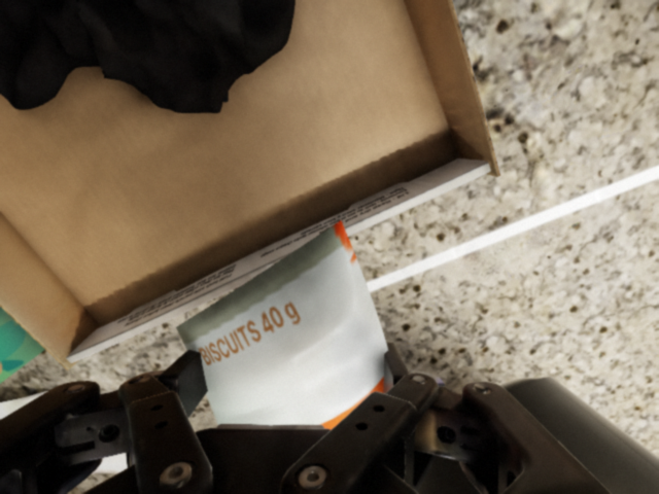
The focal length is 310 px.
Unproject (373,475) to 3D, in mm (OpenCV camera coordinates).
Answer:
(9, 49, 67)

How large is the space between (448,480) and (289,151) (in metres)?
0.22

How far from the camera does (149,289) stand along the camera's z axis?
0.818ft

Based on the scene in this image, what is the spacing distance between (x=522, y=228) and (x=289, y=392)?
0.688 ft

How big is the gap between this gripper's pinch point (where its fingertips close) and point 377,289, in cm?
11.1

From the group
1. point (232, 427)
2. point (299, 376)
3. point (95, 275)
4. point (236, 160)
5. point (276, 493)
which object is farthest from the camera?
point (95, 275)

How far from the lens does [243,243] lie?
0.24 meters

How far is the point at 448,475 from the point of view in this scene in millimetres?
171

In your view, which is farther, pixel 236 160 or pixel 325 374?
pixel 236 160

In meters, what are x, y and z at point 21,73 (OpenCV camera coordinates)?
(-0.171, -0.096, 0.175)

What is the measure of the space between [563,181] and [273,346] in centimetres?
23.4

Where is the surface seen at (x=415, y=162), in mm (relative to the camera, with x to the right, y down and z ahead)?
(59, -58, 214)

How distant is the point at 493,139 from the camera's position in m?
0.22

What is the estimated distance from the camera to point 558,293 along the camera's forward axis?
0.26m

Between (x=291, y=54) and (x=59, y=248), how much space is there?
222mm

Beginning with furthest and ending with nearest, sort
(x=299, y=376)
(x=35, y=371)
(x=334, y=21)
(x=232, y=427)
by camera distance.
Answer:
(x=35, y=371)
(x=334, y=21)
(x=299, y=376)
(x=232, y=427)

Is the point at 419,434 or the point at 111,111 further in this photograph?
the point at 111,111

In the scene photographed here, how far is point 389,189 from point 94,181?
0.678 ft

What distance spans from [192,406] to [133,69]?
7.13 inches

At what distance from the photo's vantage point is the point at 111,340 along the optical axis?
0.22 m

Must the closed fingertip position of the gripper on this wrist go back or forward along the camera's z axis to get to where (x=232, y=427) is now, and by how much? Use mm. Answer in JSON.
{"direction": "back", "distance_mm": 76}

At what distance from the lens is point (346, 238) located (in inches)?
4.73

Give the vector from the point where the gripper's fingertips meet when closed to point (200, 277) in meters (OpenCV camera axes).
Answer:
(-0.085, -0.031, 0.085)

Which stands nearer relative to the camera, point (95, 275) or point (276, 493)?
point (276, 493)

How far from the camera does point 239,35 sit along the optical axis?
0.16 m

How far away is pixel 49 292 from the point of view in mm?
237

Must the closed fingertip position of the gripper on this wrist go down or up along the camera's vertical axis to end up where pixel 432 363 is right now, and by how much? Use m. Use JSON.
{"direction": "down", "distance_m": 0.049}
